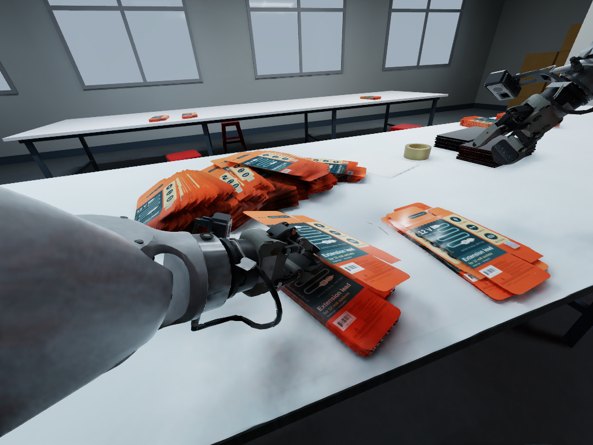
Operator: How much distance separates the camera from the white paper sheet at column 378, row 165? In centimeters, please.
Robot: ~99.3cm
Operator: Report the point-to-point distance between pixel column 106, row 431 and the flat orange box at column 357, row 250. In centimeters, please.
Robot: ~39.2cm
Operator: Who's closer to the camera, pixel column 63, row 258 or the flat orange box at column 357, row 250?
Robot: Pixel column 63, row 258
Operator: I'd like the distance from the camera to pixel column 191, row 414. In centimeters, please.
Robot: ~28.9cm
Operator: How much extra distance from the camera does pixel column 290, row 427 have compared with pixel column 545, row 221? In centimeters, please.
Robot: ~24.3cm
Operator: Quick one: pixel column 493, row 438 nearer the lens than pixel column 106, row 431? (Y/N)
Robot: N
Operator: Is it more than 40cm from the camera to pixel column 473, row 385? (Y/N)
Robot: Y
